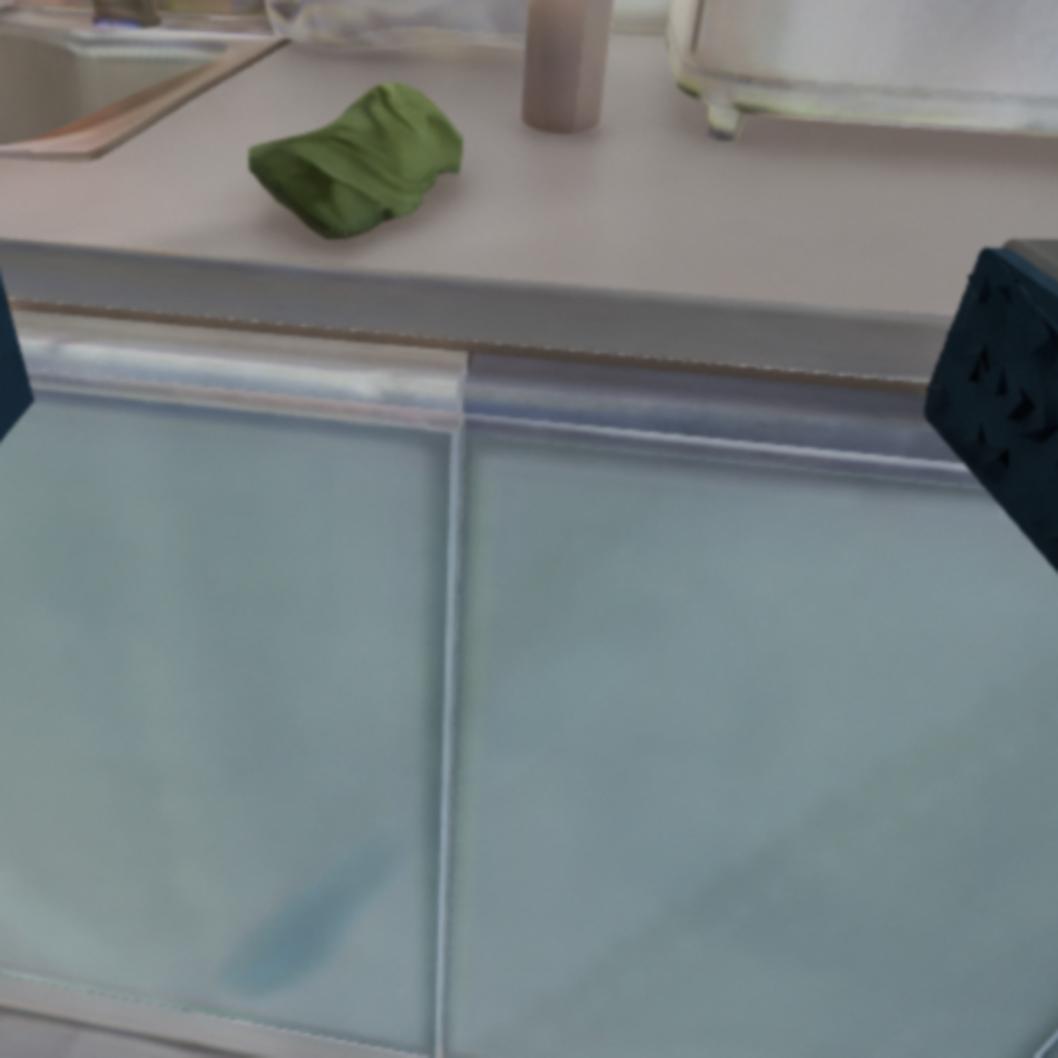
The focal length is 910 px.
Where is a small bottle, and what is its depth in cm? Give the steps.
Pixel: (558, 70)
Edge pixels: (523, 55), (608, 60)
Size in the image = sqrt((608 - 523)^2 + (60 - 55)^2) = 85 px
True size: about 4.3 cm
Distance = focal length * true size / size in the image = 910 * 4.3 / 85 = 46.0 cm
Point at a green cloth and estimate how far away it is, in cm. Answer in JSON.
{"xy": [334, 202], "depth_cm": 34.3}
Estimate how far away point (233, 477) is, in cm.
41.1
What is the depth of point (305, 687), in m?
0.488
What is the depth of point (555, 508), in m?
0.392
